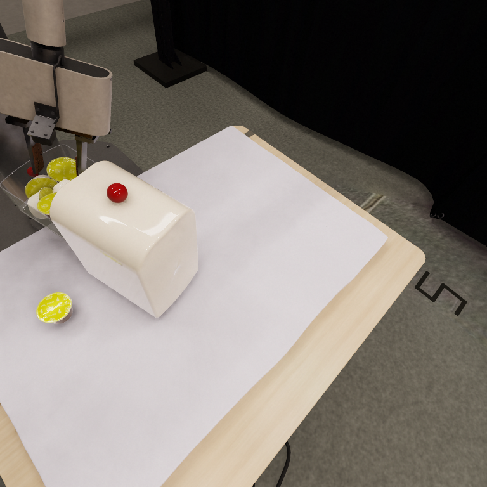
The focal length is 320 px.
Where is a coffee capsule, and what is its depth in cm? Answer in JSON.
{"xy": [60, 314], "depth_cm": 50.2}
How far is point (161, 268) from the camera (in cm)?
43.5
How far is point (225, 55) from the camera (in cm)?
196.6
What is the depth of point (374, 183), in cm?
170.3
